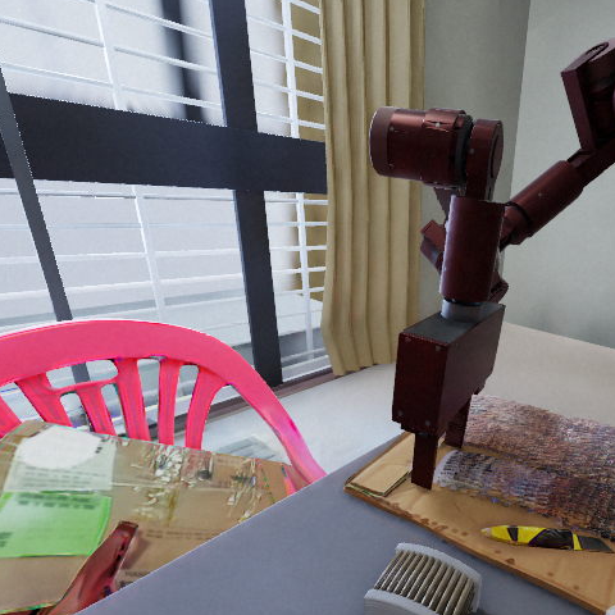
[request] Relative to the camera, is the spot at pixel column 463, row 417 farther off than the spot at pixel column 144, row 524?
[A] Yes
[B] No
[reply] [B]
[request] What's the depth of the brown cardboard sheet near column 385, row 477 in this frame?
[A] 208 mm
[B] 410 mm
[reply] [B]
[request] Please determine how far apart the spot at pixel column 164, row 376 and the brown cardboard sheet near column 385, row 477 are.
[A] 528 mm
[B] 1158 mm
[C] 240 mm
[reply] [A]
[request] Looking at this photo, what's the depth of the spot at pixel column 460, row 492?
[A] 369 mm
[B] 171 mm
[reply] [A]
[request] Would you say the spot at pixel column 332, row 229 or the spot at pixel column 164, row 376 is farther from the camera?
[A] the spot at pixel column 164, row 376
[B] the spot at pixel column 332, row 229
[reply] [B]
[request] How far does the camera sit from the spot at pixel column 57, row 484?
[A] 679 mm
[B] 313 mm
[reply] [A]
